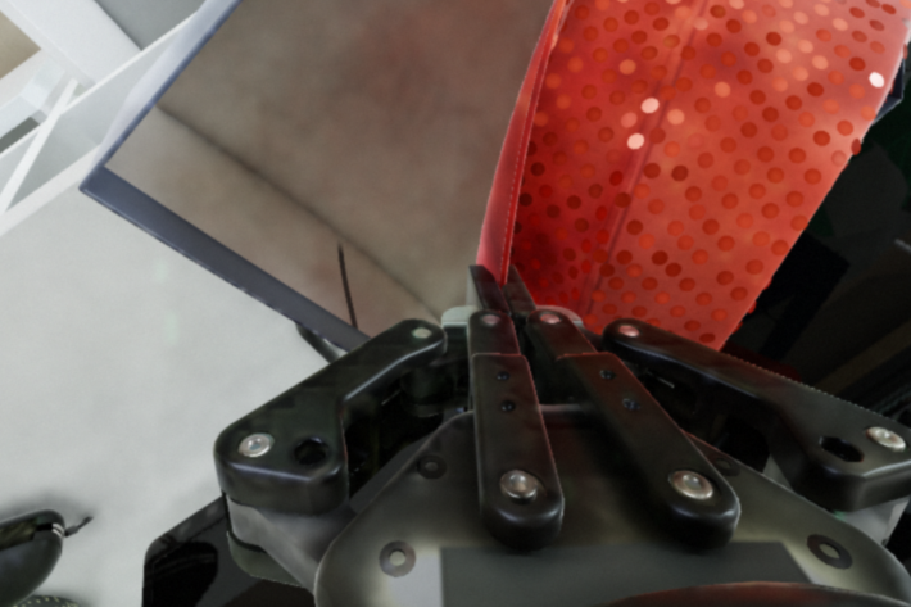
if the hand moves 2 in straight ahead, does it still fall short of the black elongated case at <5, 579> Yep.
Using the camera on my hand, how far up or down is the black elongated case at <5, 579> from where I point, in inches? Positive means down. 10.8
How far is the black elongated case at <5, 579> displaced sideways from the gripper fingers, in inches? Positive means right. -12.8
